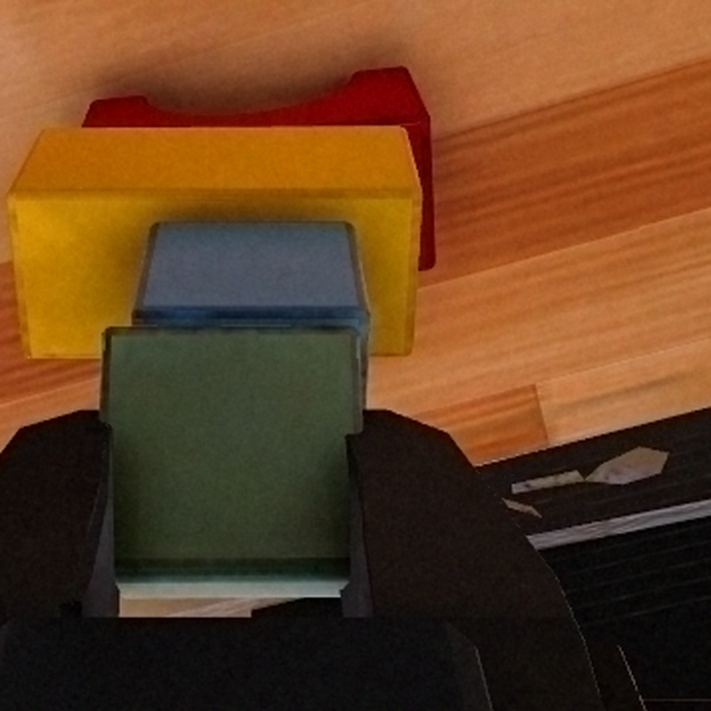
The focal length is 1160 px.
Q: in the gripper's frame, how should the end effector translate to align with the yellow block @ (100, 226)? Roughly is fine. Don't use digits.
Answer:
two centimetres to the left and one centimetre up
How far must the end effector move forward until its tips are level with the yellow block @ (100, 226)? Roughly is fine. Don't use digits.
Answer:
four centimetres
